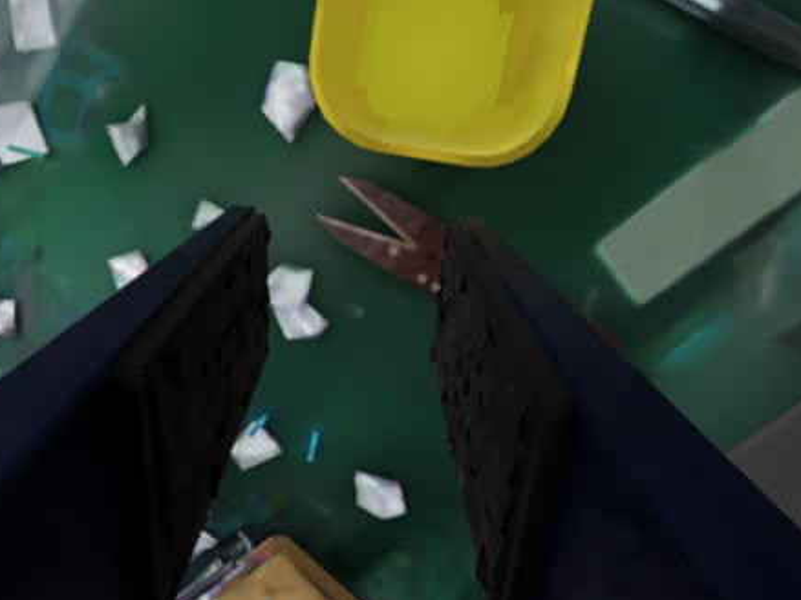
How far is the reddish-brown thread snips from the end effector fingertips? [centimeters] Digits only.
8.2
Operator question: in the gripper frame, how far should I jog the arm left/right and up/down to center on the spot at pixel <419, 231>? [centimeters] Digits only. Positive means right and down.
[1.8, 1.1]
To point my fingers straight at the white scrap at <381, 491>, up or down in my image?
down
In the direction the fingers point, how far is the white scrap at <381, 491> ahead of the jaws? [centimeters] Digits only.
6.9
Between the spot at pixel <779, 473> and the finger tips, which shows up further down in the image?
the spot at pixel <779, 473>
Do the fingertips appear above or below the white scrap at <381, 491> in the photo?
above
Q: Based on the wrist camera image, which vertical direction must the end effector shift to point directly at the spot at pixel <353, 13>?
up
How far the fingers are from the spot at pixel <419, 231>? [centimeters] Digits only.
8.2
